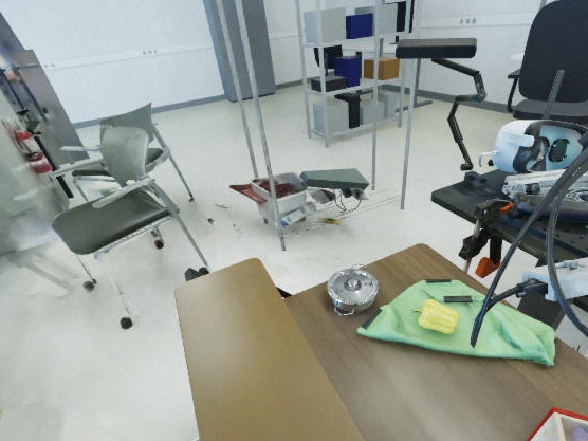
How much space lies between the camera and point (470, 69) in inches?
26.34

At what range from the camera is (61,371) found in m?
1.390

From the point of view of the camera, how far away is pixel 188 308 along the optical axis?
0.472m

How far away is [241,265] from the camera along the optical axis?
54.0 cm

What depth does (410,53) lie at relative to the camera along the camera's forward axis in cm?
74.6

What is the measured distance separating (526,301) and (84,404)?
1.582 metres

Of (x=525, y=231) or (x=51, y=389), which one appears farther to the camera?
(x=51, y=389)

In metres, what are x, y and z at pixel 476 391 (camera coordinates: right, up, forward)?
(0.269, -0.254, 0.429)

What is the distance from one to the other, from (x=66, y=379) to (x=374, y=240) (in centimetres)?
168.4

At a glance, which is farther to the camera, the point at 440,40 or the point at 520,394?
the point at 440,40

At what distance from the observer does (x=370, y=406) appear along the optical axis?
0.432m

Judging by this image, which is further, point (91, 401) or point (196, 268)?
point (196, 268)

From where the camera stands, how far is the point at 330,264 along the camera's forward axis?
1767 millimetres

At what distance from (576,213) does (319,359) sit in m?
0.545

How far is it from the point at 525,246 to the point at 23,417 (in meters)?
1.796

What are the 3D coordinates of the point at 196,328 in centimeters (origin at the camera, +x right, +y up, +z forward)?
(-13.6, -15.4, 43.7)

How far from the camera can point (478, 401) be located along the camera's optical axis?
41.8 cm
